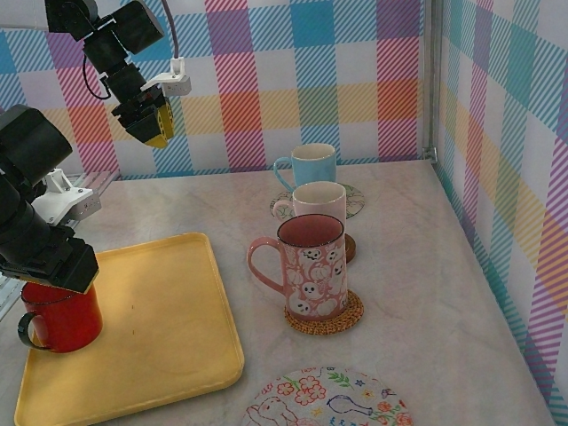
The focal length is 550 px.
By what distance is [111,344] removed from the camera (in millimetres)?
737

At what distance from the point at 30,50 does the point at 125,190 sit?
14.42 inches

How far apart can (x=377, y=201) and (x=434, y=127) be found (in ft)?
0.888

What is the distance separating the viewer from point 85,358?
0.717m

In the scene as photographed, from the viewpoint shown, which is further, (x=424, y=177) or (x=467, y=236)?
(x=424, y=177)

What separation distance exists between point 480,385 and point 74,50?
1.040 m

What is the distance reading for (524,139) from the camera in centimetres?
68.4

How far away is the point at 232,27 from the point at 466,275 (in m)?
0.700

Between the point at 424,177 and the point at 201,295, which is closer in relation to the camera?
the point at 201,295

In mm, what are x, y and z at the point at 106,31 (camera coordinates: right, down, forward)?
(-283, -288, 876)

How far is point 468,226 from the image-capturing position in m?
0.990

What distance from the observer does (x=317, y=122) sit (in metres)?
1.240

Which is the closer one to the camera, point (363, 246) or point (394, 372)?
point (394, 372)

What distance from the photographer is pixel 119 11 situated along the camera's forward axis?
865 millimetres

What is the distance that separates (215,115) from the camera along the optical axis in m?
1.246

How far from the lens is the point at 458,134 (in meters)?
1.023

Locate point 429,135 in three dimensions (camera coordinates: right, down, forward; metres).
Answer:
(0.317, -0.170, 1.207)
